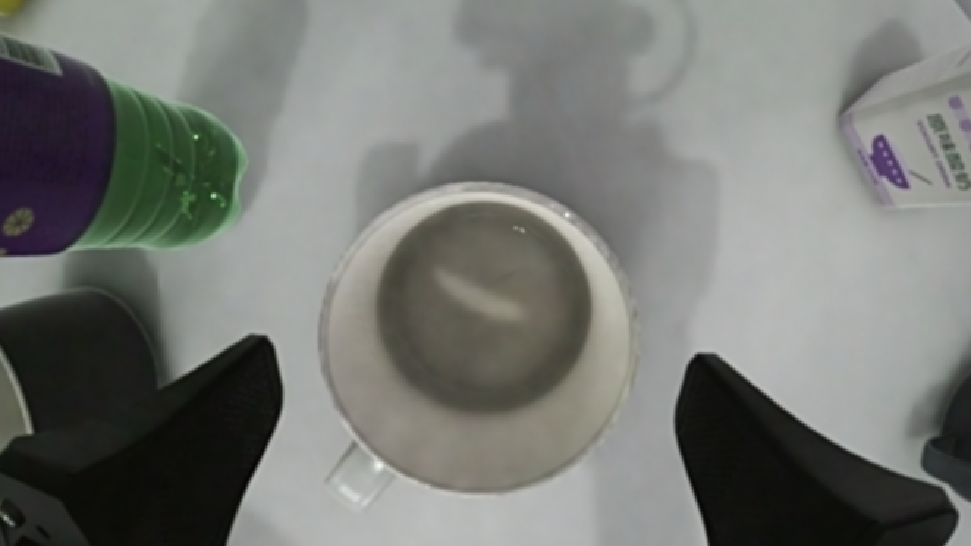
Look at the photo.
By how much should the gripper move forward to bring its tips level with the spot at pixel (273, 458)? Report lengths in mm. Just the number.
63
Please give the horizontal and the vertical move that line up the jaws with the spot at pixel (273, 458). Report lengths in mm. Just the number. Positive means right and down.
(-103, 102)
How far apart are the jaw tips and the white mug at (478, 366)? Report lengths in mm. Just the number.
93
in gripper frame, up/down to the spot at pixel (920, 175)? Report lengths in mm. Just the number. Count down as positive.
-45
How far does the arm still need to advance before the fingertips are even with the spot at pixel (920, 175)? Report lengths in mm. Just the number.
78
Is the spot at pixel (336, 449) on the left or right of the gripper as seen in the photo?
left
